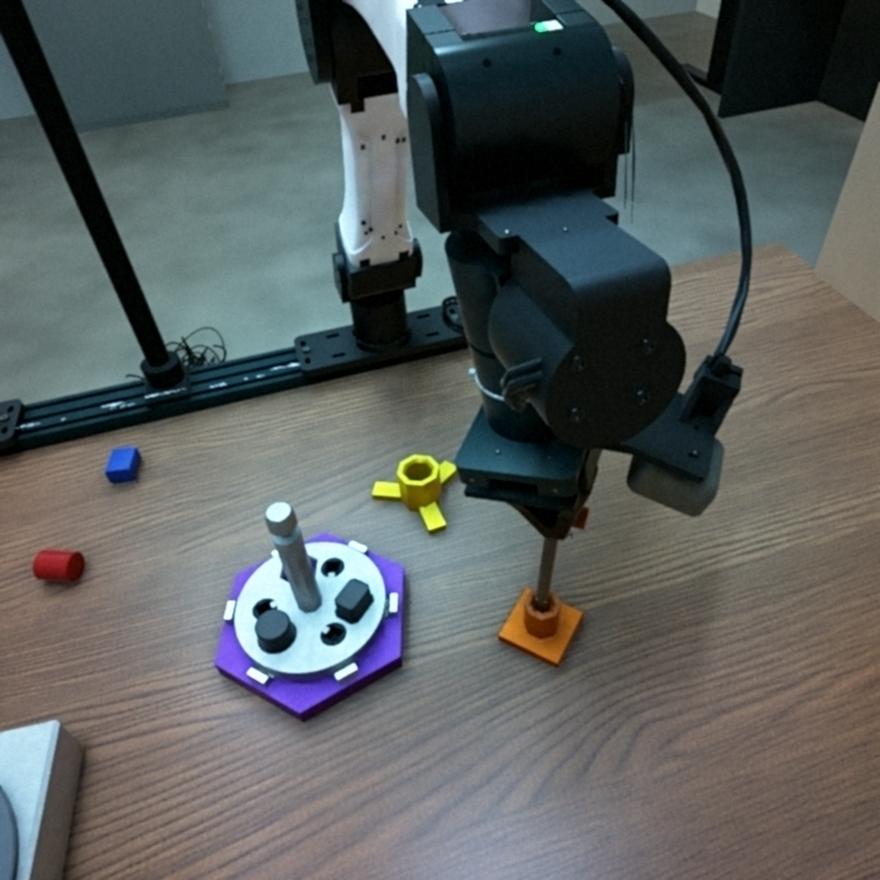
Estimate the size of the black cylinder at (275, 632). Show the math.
Actual span: about 3.1 cm
Opposite edges: (266, 612), (284, 650)
Span in the image = sqrt((284 - 266)^2 + (650 - 612)^2) = 42 px
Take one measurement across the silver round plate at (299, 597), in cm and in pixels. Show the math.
Actual span: about 11.6 cm
Opposite edges: (289, 680), (333, 543)
Span in the image = sqrt((333 - 289)^2 + (680 - 543)^2) = 144 px
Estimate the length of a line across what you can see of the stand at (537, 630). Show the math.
Actual span: about 5.1 cm
Opposite edges: (526, 654), (556, 594)
Span in the image = sqrt((556 - 526)^2 + (654 - 594)^2) = 67 px
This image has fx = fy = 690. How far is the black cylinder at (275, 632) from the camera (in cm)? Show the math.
Distance from the camera = focal length * actual span / span in the image = 690 * 3.1 / 42 = 50.9 cm
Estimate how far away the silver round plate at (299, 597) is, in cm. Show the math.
Distance from the camera = focal length * actual span / span in the image = 690 * 11.6 / 144 = 55.6 cm
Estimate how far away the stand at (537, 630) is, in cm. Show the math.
Distance from the camera = focal length * actual span / span in the image = 690 * 5.1 / 67 = 52.5 cm
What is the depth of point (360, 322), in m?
0.753
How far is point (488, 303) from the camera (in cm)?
30.4
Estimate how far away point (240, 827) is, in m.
0.447
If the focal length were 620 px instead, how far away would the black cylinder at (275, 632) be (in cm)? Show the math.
Distance from the camera = focal length * actual span / span in the image = 620 * 3.1 / 42 = 45.8 cm
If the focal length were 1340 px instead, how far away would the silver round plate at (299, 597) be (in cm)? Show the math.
Distance from the camera = focal length * actual span / span in the image = 1340 * 11.6 / 144 = 107.9 cm
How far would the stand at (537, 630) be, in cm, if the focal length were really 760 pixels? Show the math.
Distance from the camera = focal length * actual span / span in the image = 760 * 5.1 / 67 = 57.9 cm
